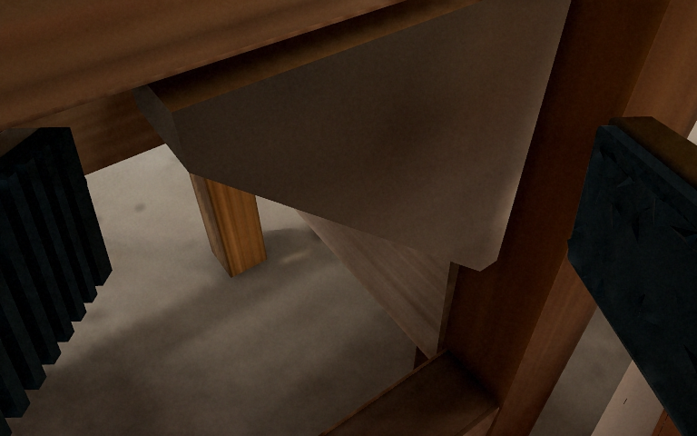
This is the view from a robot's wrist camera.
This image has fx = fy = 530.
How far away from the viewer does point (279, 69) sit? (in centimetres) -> Approx. 6.8 cm
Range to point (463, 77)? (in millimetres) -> Approx. 90 mm
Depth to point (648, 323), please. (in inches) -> Approx. 2.4 in
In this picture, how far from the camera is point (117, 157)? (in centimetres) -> Approx. 39.6 cm
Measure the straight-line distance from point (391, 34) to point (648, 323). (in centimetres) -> Approx. 5.0 cm
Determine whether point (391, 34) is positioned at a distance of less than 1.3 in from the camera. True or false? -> False
